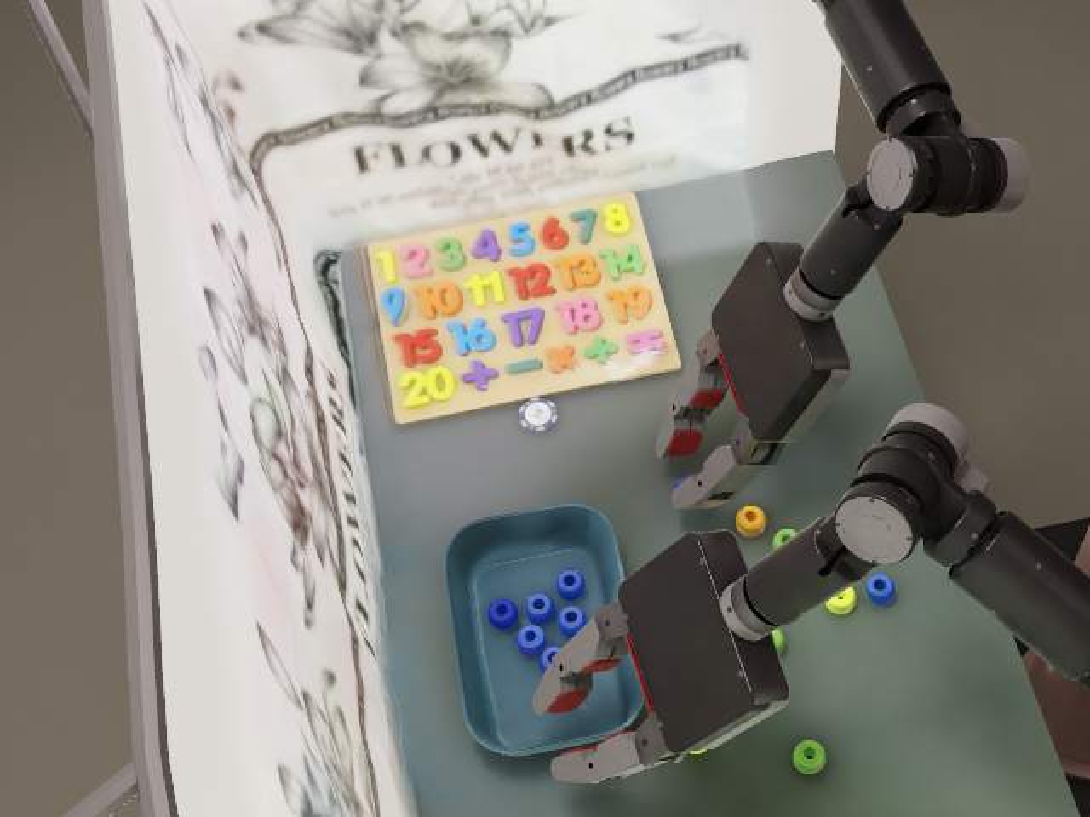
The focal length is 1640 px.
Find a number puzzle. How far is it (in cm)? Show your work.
Pixel: (564, 315)
Edge pixels: (381, 335), (658, 280)
Apparent span = sqrt((658 - 381)**2 + (335 - 280)**2) = 282 px
Actual span ~ 29.5 cm
Distance from the camera = focal length * actual span / apparent span = 1640 * 29.5 / 282 = 171.6 cm
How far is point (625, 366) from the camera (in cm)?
167.0
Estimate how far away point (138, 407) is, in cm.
82.8
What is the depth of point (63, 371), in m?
2.597
